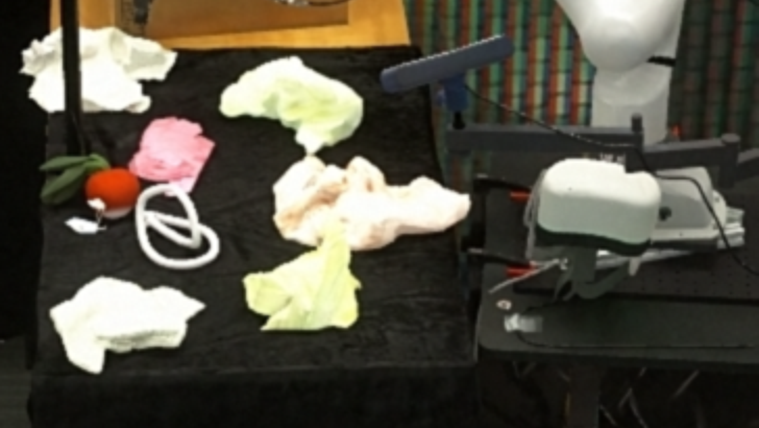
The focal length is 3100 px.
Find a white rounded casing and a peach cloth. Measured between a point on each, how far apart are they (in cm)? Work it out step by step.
White rounded casing: at (614, 220), depth: about 439.3 cm
Peach cloth: at (368, 205), depth: about 451.4 cm
Offset across the image: about 33.9 cm
Depth offset = 451.4 - 439.3 = 12.1 cm
Distance = sqrt(offset across the image^2 + depth offset^2) = sqrt(33.9^2 + 12.1^2) = 36.0 cm
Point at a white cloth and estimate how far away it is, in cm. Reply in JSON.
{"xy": [76, 320], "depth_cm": 433.0}
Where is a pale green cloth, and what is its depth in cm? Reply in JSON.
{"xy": [336, 113], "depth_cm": 478.5}
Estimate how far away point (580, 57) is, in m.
5.63
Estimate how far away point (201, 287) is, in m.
4.46
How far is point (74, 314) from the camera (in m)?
4.34
